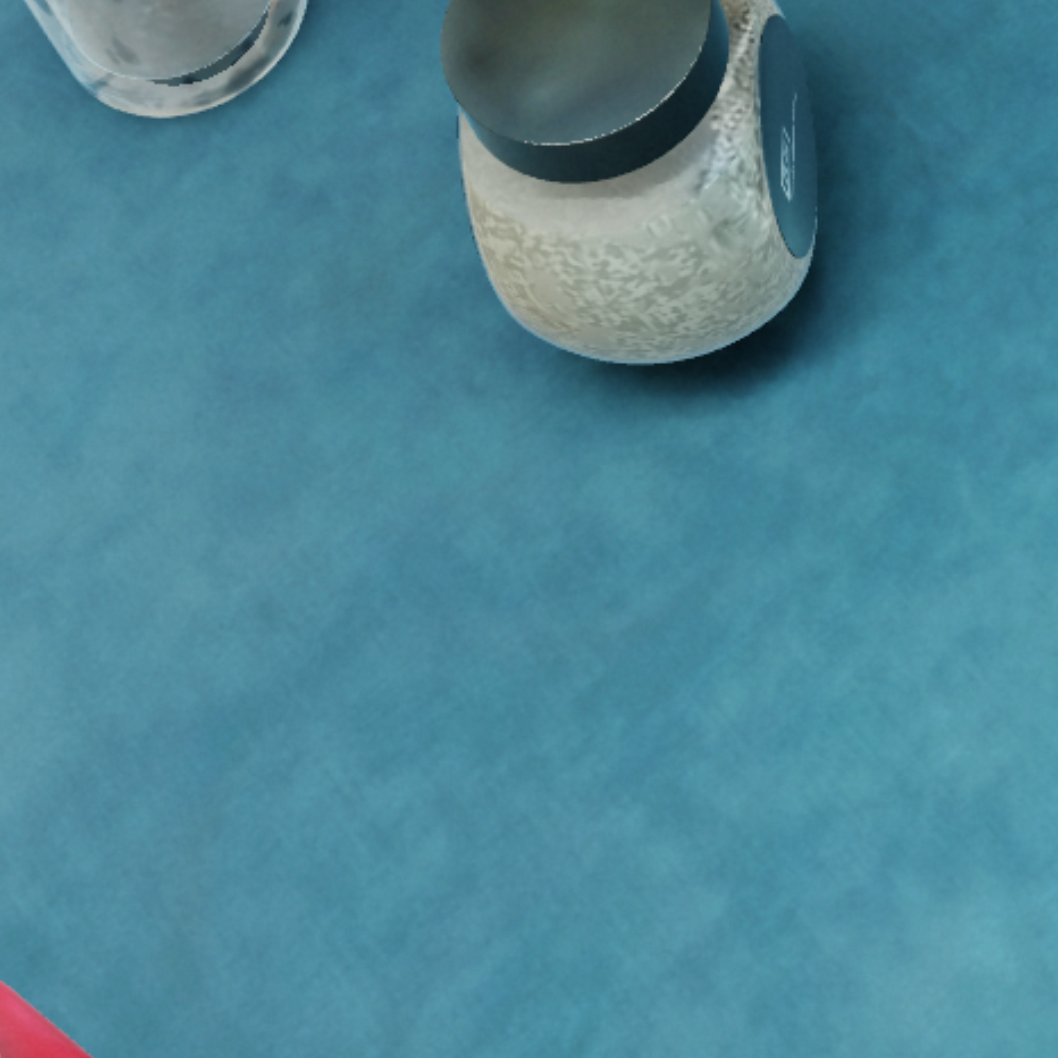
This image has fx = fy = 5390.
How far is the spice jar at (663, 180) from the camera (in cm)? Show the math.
Physical size: about 9.1 cm
Edge pixels: (495, 292), (806, 86)
Size in the image = sqrt((806 - 495)^2 + (292 - 86)^2) = 373 px
Distance = focal length * physical size / size in the image = 5390 * 9.1 / 373 = 131.5 cm
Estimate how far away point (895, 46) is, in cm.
130.8
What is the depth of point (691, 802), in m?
1.217
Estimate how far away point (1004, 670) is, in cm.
121.3
